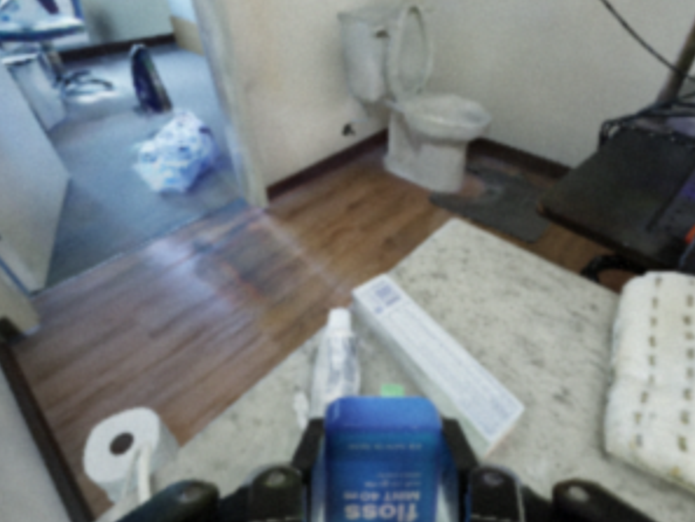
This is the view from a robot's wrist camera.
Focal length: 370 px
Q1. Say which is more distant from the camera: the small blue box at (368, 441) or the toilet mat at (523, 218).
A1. The toilet mat.

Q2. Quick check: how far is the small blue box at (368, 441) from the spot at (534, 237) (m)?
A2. Roughly 1.74 meters.

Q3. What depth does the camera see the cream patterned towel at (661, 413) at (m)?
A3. Roughly 0.22 meters.

